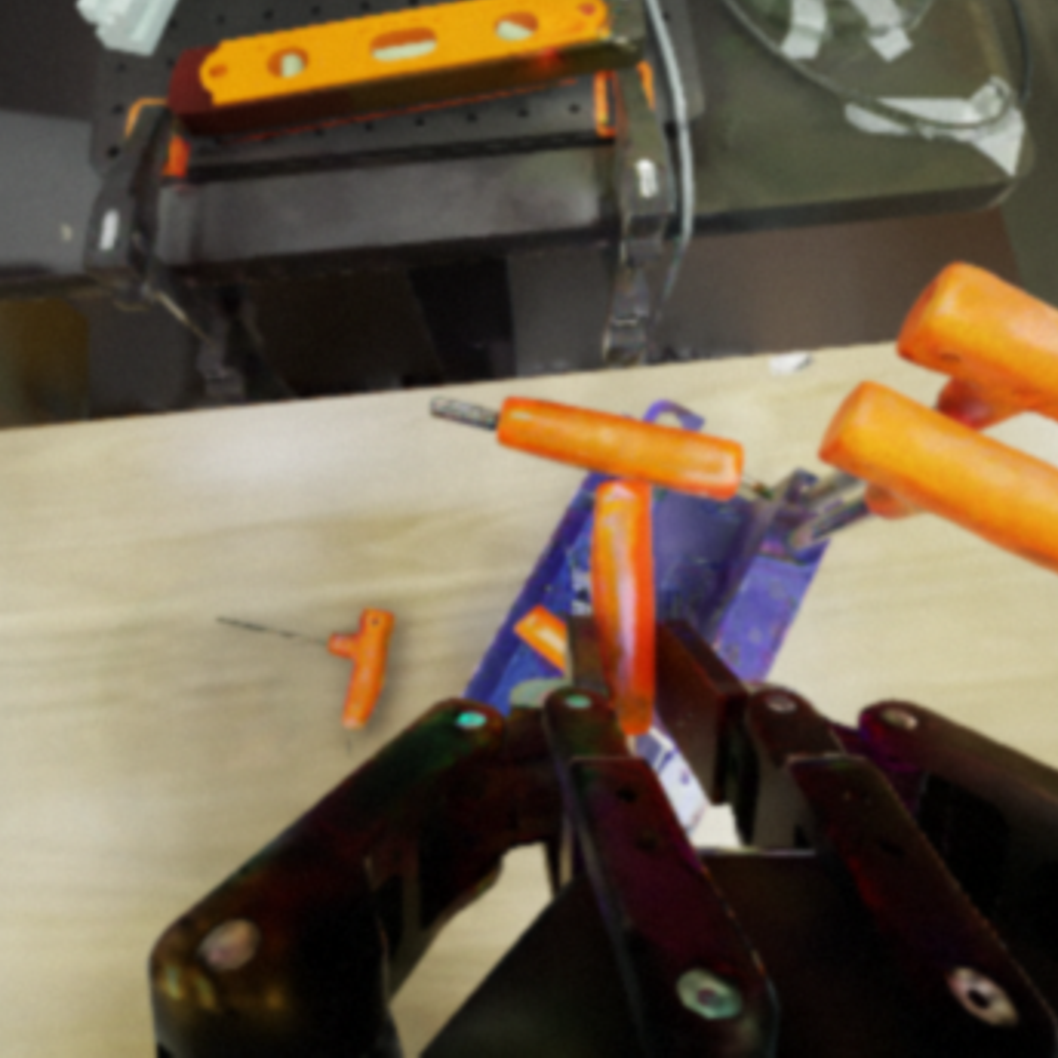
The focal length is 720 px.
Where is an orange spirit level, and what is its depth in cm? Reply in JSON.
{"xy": [364, 59], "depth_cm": 33.5}
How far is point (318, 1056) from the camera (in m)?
0.07
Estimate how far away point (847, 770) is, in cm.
9.6
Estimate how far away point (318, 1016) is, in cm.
6.7
